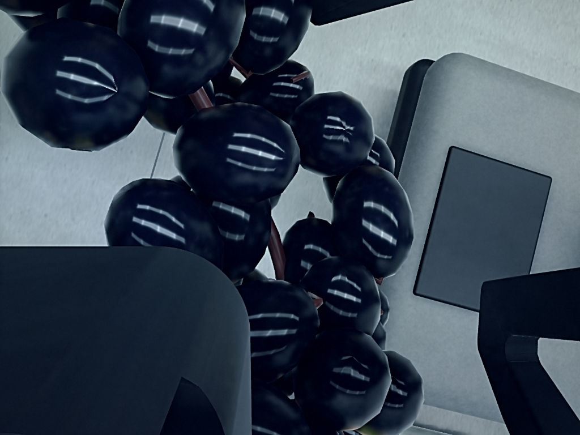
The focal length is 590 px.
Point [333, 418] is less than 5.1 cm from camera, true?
no
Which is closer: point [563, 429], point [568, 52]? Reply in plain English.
I'd say point [563, 429].
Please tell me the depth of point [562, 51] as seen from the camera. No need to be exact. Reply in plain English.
Around 102 cm.
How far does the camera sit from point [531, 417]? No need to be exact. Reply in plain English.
It's roughly 9 cm from the lens.
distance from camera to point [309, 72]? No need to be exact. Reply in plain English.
Looks like 15 cm.
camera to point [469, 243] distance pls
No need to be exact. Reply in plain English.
It's about 76 cm away.
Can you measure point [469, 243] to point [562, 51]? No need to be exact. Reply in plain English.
I get 48 cm.
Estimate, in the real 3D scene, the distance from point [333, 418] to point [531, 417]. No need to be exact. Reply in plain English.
It comes to 3 cm.
